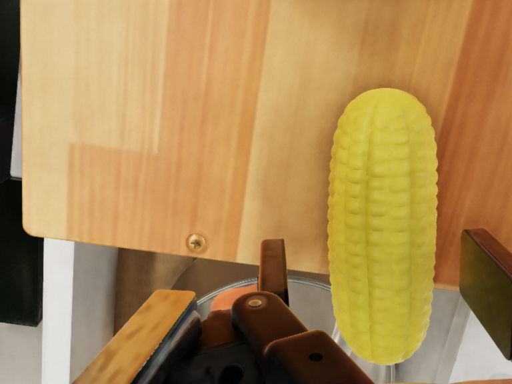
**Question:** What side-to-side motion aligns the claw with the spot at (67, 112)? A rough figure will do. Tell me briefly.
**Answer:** For the spot at (67, 112): 10 centimeters to the left.

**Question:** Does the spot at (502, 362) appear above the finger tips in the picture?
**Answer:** No.

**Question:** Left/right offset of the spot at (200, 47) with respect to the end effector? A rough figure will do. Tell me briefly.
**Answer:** 5 centimeters to the left.

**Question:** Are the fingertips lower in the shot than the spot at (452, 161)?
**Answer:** Yes.

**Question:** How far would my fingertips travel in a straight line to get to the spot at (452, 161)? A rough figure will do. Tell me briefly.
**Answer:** roughly 4 centimeters

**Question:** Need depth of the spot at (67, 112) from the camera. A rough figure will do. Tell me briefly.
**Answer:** 18 centimeters from the camera.

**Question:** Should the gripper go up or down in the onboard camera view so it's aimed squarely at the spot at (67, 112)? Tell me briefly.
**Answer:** Up in the wrist-cam view.

